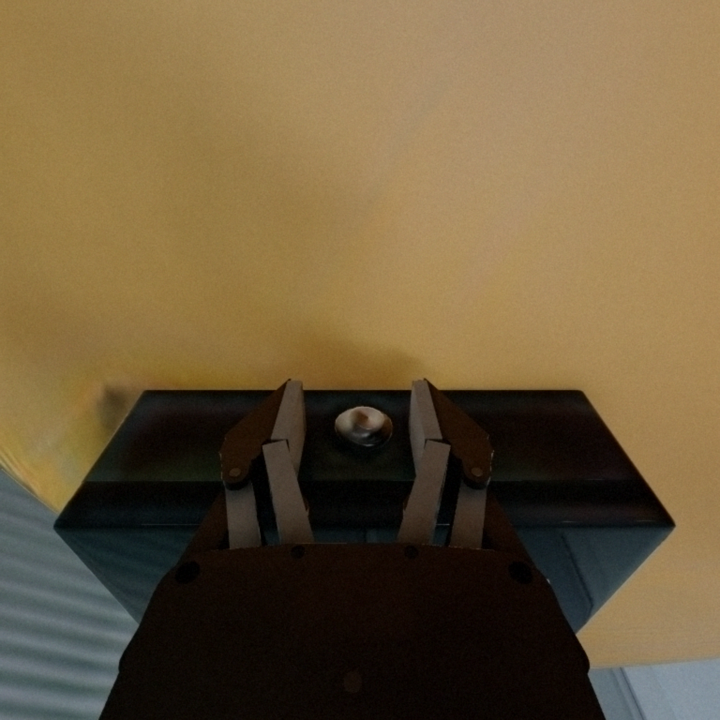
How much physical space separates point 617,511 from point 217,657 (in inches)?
6.00

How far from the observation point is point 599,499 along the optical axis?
155 millimetres

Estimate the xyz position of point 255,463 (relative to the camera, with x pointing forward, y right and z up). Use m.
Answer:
(0.125, -0.034, -0.034)

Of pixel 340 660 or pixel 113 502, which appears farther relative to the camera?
pixel 113 502

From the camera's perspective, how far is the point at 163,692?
0.201 ft

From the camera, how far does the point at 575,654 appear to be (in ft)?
0.216

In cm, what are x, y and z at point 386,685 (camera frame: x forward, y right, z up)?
(6.2, 0.4, -5.3)

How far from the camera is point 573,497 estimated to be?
0.156 metres

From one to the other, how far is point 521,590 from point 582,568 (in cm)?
12.3

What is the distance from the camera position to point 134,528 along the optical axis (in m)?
0.147

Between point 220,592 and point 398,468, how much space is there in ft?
0.335

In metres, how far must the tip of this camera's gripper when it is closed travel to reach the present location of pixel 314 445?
0.029

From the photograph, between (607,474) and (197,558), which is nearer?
(197,558)

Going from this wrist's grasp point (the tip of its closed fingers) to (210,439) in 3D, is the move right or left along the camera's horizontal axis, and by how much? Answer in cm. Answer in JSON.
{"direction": "left", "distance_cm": 6.9}

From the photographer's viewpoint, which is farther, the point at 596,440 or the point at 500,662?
the point at 596,440

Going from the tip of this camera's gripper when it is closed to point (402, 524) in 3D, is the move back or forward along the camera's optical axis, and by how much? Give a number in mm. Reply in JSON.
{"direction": "back", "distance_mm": 68}

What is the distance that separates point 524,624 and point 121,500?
0.152 metres

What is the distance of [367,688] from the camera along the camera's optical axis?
2.43 inches

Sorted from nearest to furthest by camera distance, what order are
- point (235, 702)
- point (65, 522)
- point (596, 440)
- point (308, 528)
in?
point (235, 702) → point (308, 528) → point (65, 522) → point (596, 440)

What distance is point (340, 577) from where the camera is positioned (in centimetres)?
7.7

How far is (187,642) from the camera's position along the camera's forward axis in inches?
2.65

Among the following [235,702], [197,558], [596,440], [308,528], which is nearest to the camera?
[235,702]

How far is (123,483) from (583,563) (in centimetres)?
19.9

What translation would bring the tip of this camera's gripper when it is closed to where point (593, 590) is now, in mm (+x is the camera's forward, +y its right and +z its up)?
(10, 112, -90)

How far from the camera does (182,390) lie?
207 mm

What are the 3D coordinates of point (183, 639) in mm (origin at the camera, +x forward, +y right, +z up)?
(68, -31, -50)

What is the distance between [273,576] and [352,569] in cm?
1.6
